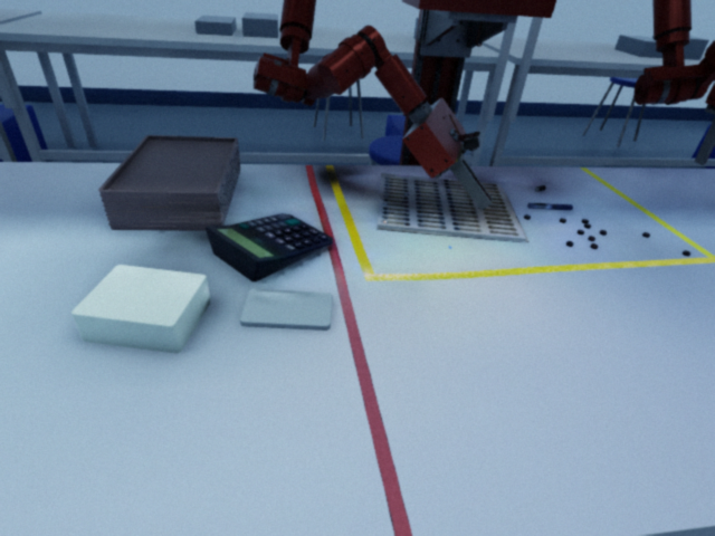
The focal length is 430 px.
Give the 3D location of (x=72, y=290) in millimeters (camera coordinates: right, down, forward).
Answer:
(-350, 28, 532)

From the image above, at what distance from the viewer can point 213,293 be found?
0.55 meters

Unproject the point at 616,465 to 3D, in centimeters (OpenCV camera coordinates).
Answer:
(23.3, 17.7, 39.1)

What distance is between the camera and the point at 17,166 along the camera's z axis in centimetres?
79.9

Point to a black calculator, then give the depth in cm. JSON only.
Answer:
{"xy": [253, 258], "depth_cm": 54.4}

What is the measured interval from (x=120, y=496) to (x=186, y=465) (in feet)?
0.17

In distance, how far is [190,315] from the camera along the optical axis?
47.7cm

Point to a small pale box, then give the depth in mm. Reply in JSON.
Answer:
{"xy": [145, 295], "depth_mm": 474}

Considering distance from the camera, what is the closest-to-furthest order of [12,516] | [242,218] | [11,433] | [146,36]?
[12,516]
[11,433]
[242,218]
[146,36]

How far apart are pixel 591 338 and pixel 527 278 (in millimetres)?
124

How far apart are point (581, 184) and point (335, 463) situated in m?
0.80

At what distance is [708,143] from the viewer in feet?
2.70

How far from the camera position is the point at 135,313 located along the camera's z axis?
0.45 meters

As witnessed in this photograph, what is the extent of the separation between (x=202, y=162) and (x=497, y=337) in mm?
544

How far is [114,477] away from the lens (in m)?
0.35

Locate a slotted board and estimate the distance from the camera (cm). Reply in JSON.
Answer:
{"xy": [406, 193], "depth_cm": 80.1}

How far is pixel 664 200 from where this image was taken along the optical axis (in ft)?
2.85

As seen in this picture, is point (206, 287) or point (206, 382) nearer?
point (206, 382)

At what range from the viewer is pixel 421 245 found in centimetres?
67.2
